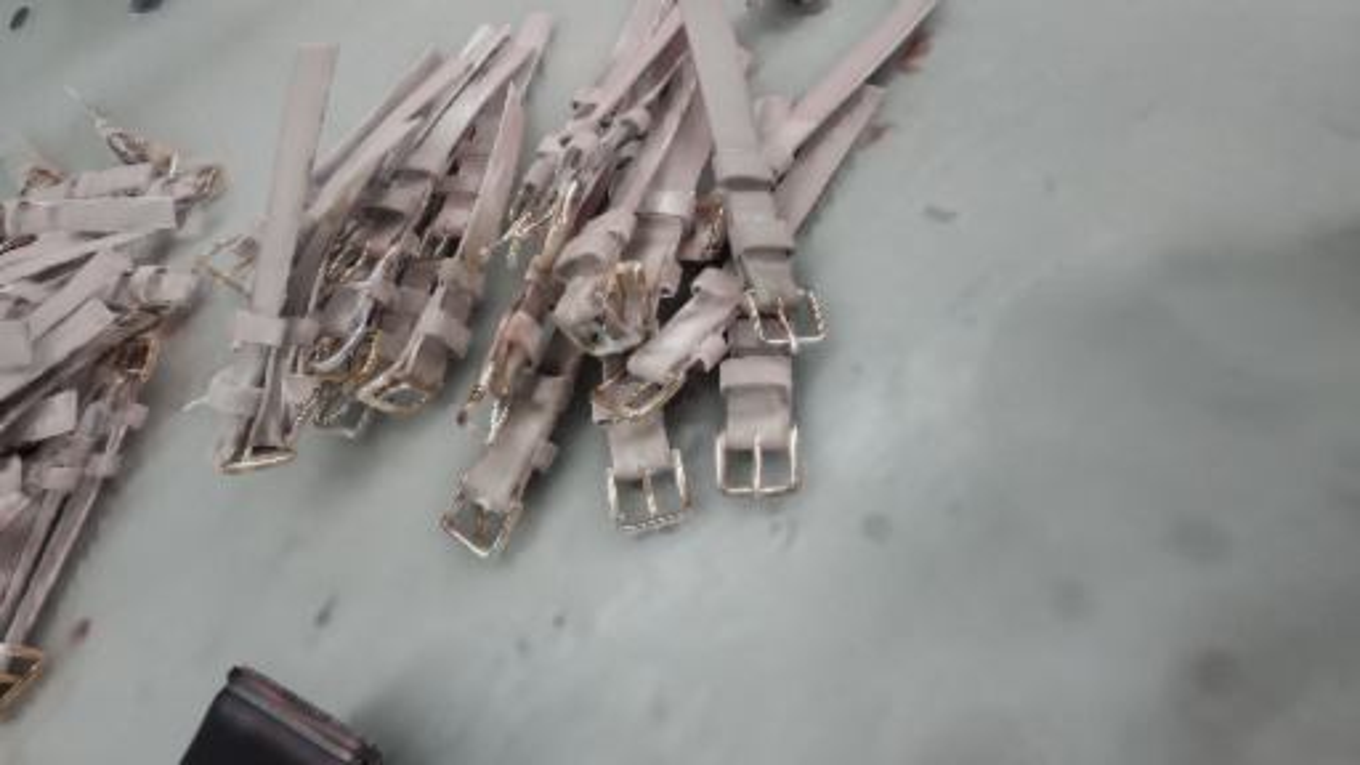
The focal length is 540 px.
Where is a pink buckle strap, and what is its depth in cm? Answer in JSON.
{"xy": [713, 309], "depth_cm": 18.3}
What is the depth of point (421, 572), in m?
0.195
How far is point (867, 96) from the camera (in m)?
0.215
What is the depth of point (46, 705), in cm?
21.9
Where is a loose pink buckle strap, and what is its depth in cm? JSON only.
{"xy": [463, 274], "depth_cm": 21.8}
